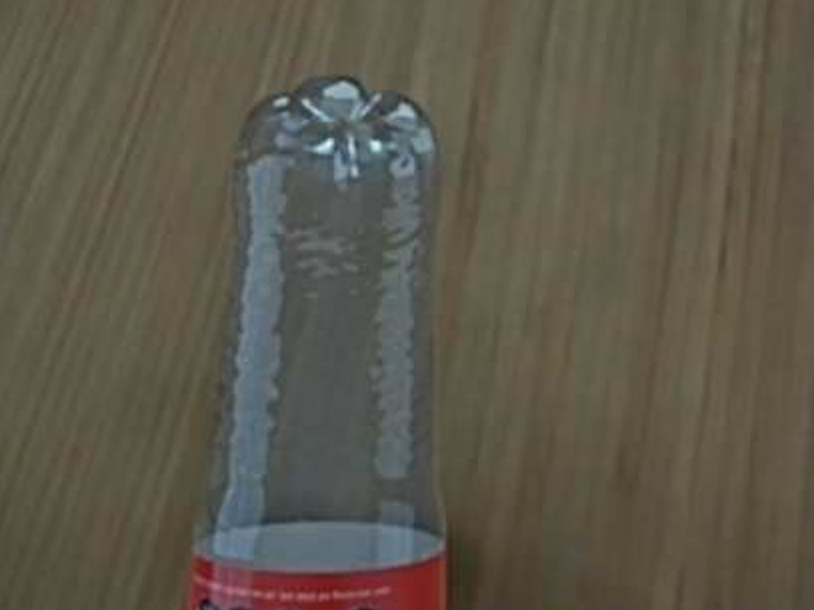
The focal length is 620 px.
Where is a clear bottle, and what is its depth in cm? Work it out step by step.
Pixel: (353, 183)
Edges: (206, 481), (437, 481)
Apparent size = 437 − 206 = 231 px
True size ≈ 5.7 cm
Distance from the camera = focal length × true size ÷ apparent size = 620 × 5.7 ÷ 231 = 15.3 cm
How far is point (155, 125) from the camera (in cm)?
24.5
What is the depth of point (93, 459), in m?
0.213
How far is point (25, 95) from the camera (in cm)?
26.2
